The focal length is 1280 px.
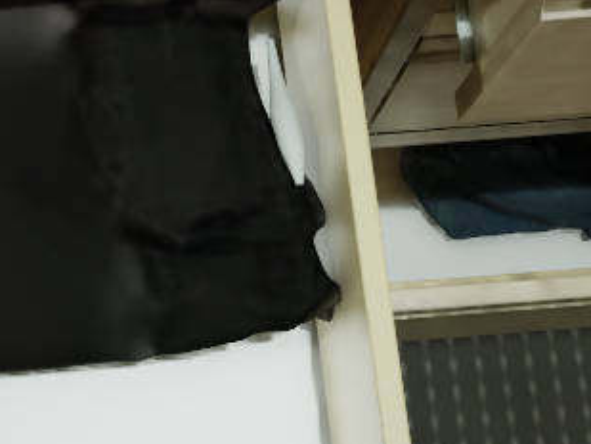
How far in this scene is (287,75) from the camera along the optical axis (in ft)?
2.50

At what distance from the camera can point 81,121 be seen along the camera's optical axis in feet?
2.13

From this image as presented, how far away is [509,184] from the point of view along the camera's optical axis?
123.7 cm

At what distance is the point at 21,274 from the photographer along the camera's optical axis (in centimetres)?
64.7

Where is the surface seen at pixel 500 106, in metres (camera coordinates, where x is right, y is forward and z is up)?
(0.119, 0.779, 0.068)

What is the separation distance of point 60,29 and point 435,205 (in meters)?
0.66

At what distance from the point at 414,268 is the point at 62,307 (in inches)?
26.10

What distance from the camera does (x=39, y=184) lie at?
64.8cm

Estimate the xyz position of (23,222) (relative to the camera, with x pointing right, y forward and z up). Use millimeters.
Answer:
(-139, 648, 0)

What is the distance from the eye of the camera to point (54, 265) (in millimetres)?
649

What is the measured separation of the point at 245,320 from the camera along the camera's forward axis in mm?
660

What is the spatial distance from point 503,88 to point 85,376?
0.29 meters

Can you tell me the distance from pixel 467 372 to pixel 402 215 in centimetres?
17.5

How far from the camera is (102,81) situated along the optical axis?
0.66m
